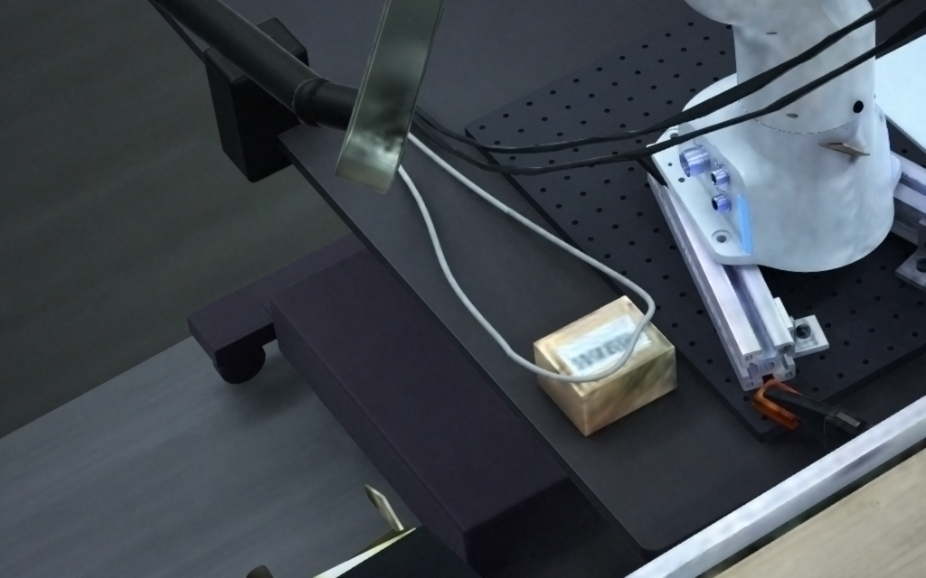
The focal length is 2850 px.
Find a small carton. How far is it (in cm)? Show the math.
Location: (599, 409)
Edge pixels: (559, 406), (674, 351)
Size in the image = √((674 − 559)² + (406 − 351)²) = 127 px
Actual size ≈ 10.6 cm
Distance = focal length × actual size / size in the image = 2850 × 10.6 / 127 = 237.9 cm
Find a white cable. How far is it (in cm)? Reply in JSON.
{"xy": [465, 300], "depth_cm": 237.0}
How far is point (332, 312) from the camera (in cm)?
315.8
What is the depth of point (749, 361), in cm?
230.0
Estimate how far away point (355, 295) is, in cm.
317.2
